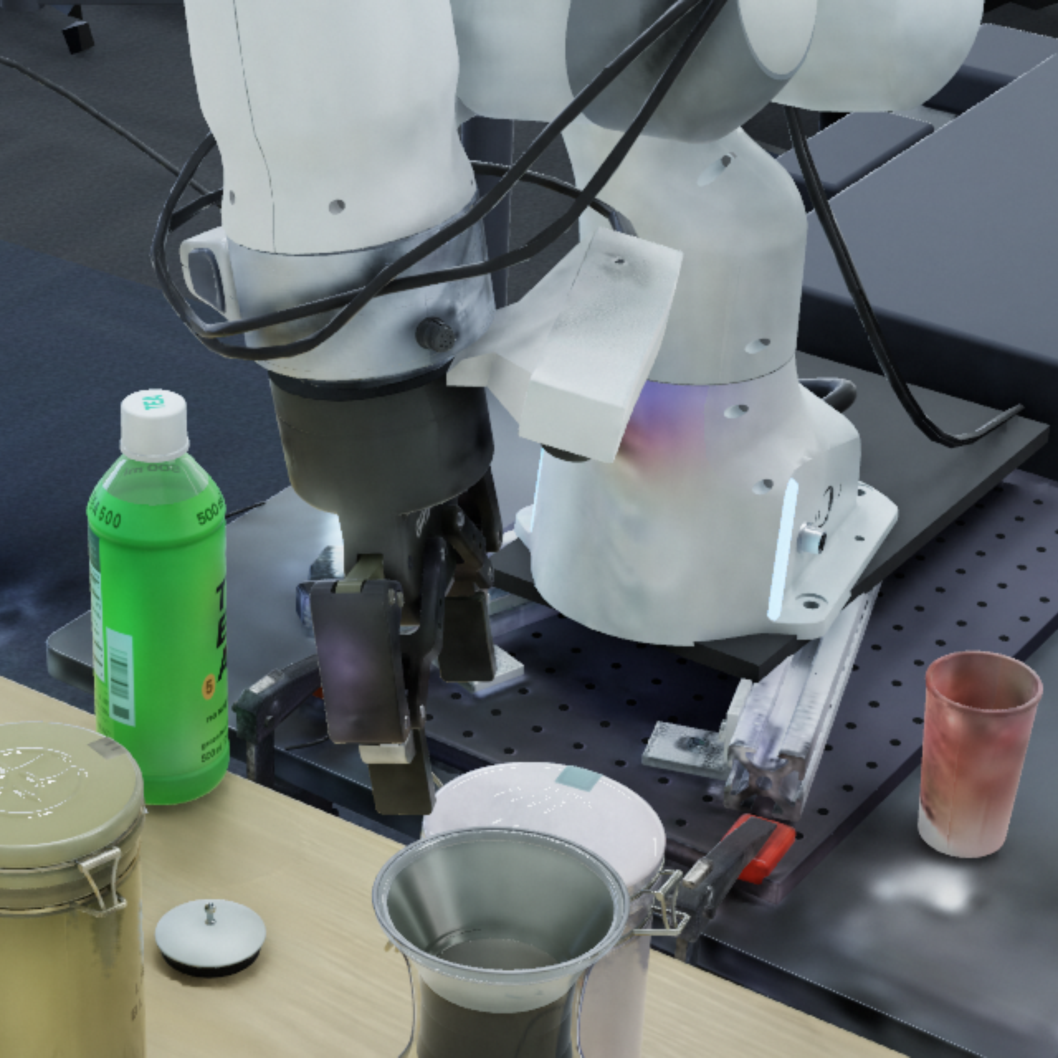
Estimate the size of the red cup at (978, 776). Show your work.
Actual span ≈ 10.0 cm
Edges: (974, 857), (986, 651)
Span in pixels = √((986 − 974)² + (857 − 651)²) = 206 px
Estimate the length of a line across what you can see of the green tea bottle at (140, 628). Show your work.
Actual span ≈ 6.4 cm
Edges: (92, 629), (226, 627)
Span in pixels = √((226 − 92)² + (629 − 627)²) = 134 px
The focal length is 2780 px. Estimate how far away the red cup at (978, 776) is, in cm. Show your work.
Distance = focal length × actual span / span in pixels = 2780 × 10.0 / 206 = 135.0 cm
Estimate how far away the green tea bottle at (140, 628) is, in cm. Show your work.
Distance = focal length × actual span / span in pixels = 2780 × 6.4 / 134 = 132.8 cm
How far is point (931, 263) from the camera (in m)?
1.757
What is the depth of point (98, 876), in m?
1.074
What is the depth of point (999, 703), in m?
1.361
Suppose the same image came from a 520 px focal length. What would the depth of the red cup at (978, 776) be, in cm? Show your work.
Distance = focal length × actual span / span in pixels = 520 × 10.0 / 206 = 25.2 cm
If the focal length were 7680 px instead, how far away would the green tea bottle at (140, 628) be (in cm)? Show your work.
Distance = focal length × actual span / span in pixels = 7680 × 6.4 / 134 = 366.8 cm
